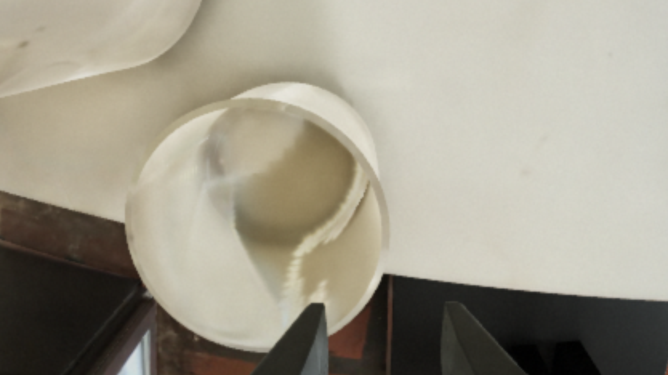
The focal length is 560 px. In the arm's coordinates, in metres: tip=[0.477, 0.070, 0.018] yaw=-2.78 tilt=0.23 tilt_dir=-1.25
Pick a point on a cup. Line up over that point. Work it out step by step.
Cup: at (300, 183)
Spot straight below the gripper: (382, 270)
Gap right in the image ~ -0.026 m
Gap up in the image ~ 0.007 m
Image right, in the arm's axes = (cos(yaw), sin(yaw)) = (cos(-2.78), sin(-2.78)) = (-0.935, -0.354)
Image up, in the arm's axes = (-sin(yaw), cos(yaw)) = (0.354, -0.935)
Move = gap right * image right + gap up * image up = -0.026 * (-0.935, -0.354) + 0.007 * (0.354, -0.935) = (0.027, 0.003) m
Goal = tip + move = (0.477, 0.070) + (0.027, 0.003) = (0.504, 0.073) m
Length of the move = sqrt(0.027**2 + 0.003**2) = 0.027 m
Lined up already (within 0.02 m)? 0.027 >= 0.02, so no
